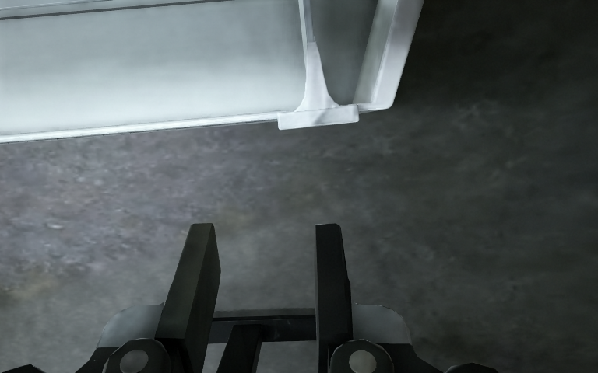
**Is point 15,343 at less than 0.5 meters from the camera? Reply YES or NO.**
NO

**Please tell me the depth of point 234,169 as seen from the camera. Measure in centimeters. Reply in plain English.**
The camera is separated from point 234,169 by 115.1 centimeters.

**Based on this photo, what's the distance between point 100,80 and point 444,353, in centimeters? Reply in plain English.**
In the real scene, point 100,80 and point 444,353 are separated by 126.2 centimeters, point to point.

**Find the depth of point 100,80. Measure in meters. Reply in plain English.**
The camera is separated from point 100,80 by 0.262 meters.

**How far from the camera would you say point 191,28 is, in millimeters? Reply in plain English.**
Point 191,28 has a depth from the camera of 257 millimeters.

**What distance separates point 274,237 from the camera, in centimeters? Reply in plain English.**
The camera is separated from point 274,237 by 118.0 centimeters.

